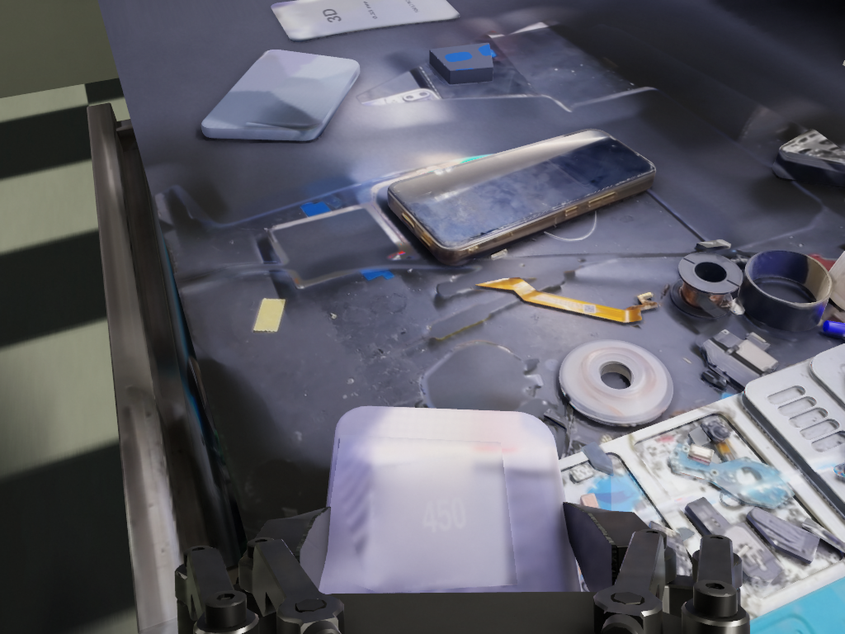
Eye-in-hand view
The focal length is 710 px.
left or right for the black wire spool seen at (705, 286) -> Right
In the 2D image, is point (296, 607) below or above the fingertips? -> Below
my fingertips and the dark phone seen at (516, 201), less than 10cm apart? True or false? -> False
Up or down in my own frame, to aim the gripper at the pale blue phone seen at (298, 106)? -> Up
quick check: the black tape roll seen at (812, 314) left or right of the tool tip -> Right
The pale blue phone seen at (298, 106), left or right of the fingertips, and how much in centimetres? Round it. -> Left: 10cm
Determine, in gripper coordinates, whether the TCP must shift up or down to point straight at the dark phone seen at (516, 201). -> Up
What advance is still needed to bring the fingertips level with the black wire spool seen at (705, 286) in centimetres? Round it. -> 14cm
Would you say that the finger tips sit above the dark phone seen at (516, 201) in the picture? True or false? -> False
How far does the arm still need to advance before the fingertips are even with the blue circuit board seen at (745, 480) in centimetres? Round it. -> 7cm
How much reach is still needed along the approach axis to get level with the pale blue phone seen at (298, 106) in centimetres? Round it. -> 30cm
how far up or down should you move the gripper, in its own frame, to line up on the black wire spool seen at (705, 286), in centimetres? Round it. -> Up: 7cm
